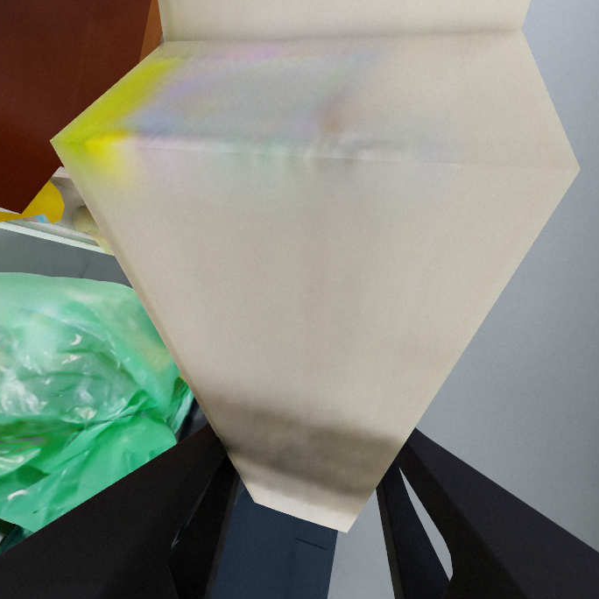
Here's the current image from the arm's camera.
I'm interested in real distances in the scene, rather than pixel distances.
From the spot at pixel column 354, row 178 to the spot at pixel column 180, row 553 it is 107 mm.
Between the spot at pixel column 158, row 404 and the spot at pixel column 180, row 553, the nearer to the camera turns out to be the spot at pixel column 180, row 553.
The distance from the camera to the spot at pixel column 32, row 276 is 555 mm.
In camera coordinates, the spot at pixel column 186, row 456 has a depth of 63 mm.
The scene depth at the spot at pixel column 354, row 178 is 21 mm.
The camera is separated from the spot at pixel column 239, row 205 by 25 mm.
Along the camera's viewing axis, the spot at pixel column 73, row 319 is 524 mm out.
